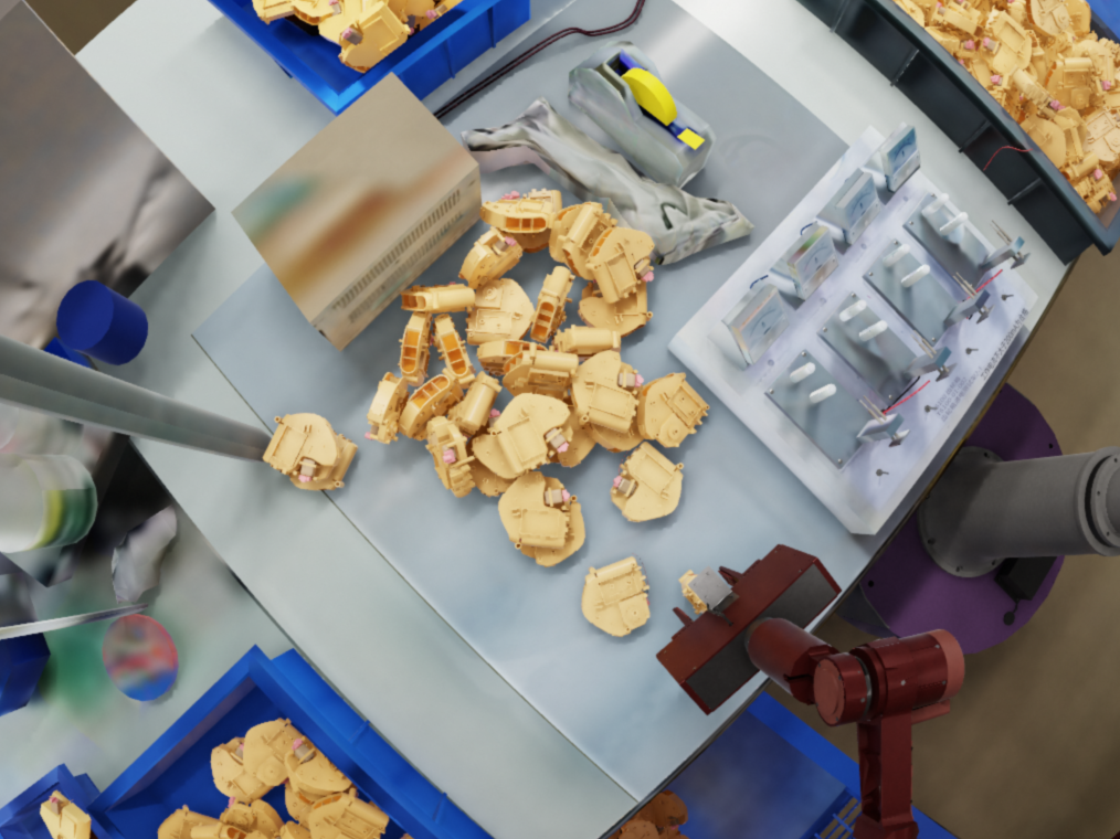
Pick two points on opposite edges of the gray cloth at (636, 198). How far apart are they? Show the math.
Real span ≈ 30.4 cm
Opposite edges: (494, 126), (722, 242)
Span in the image = √((722 - 494)² + (242 - 126)²) = 256 px
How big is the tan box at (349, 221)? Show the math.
Real span ≈ 23.7 cm
Opposite edges: (282, 284), (448, 130)
Span in the image = √((448 - 282)² + (284 - 130)²) = 226 px
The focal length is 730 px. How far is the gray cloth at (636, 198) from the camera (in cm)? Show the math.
Depth = focal length × real span / span in the image = 730 × 30.4 / 256 = 86.7 cm
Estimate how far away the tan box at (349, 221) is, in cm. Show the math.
Depth = focal length × real span / span in the image = 730 × 23.7 / 226 = 76.6 cm
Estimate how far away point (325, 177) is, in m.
0.746
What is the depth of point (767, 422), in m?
0.756
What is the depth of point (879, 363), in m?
0.758
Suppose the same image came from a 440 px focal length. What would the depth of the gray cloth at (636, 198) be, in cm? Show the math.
Depth = focal length × real span / span in the image = 440 × 30.4 / 256 = 52.2 cm
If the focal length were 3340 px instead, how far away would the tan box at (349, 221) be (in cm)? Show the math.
Depth = focal length × real span / span in the image = 3340 × 23.7 / 226 = 350.3 cm
